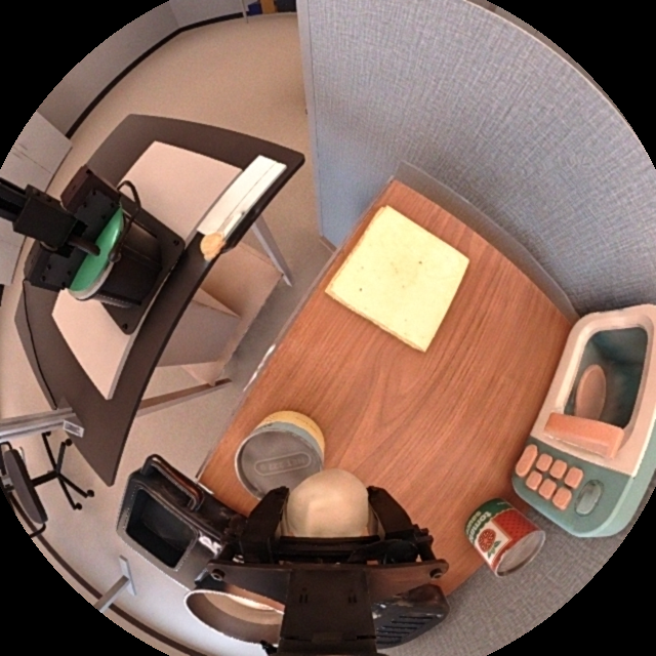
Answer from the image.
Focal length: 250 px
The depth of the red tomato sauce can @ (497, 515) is 17.3 centimeters.
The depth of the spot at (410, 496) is 20.7 centimeters.
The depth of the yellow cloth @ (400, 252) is 22.0 centimeters.
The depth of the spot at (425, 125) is 23.7 centimeters.
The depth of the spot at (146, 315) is 23.0 centimeters.
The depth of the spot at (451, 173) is 27.6 centimeters.
